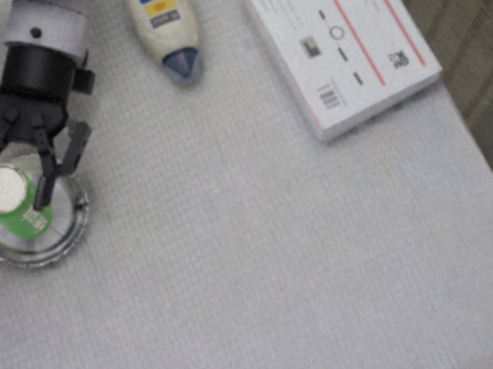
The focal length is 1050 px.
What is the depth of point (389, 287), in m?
1.241
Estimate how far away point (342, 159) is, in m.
1.277
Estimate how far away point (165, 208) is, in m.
1.259
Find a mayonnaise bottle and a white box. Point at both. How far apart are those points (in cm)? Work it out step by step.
Mayonnaise bottle: at (171, 20), depth ≈ 127.0 cm
White box: at (331, 75), depth ≈ 125.6 cm
Offset across the image ≈ 20.4 cm
Depth offset = 127.0 - 125.6 = 1.4 cm
Distance = sqrt(offset across the image^2 + depth offset^2) = sqrt(20.4^2 + 1.4^2) = 20.4 cm
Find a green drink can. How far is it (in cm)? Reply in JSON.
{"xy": [0, 189], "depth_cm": 110.1}
